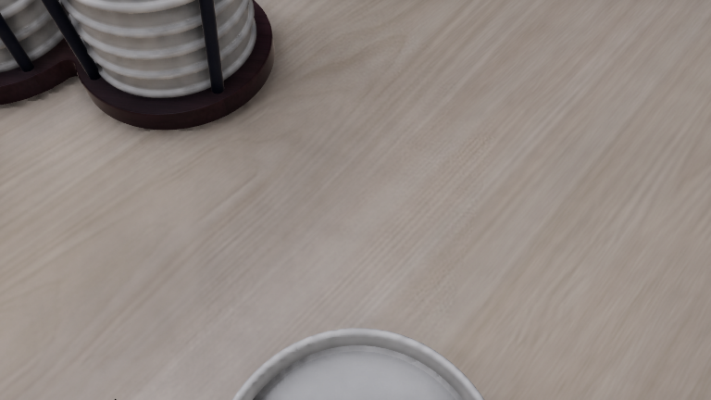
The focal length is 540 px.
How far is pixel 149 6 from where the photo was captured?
0.23 metres

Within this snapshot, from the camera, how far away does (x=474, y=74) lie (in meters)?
0.31

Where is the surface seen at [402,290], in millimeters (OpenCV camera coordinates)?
(21, 40, 238)

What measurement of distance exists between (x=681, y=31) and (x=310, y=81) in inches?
9.09

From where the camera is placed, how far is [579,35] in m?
0.33

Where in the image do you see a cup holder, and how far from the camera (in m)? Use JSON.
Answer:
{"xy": [242, 81], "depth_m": 0.283}

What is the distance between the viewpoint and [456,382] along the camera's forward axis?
0.372 ft

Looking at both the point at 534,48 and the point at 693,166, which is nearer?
the point at 693,166

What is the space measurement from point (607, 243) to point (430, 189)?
0.09 metres

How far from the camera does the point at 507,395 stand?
0.21 metres

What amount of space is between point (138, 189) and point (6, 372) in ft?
0.31

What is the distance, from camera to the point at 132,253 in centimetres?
24.5

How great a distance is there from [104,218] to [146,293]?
0.153 ft

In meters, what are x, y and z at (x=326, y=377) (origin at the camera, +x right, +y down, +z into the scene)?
(-0.006, 0.039, 0.117)

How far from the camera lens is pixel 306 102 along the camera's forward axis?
29.4cm

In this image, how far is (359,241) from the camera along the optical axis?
0.25 m

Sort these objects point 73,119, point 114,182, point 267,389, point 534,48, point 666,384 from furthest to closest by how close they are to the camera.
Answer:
point 534,48
point 73,119
point 114,182
point 666,384
point 267,389

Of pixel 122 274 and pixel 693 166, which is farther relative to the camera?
pixel 693 166
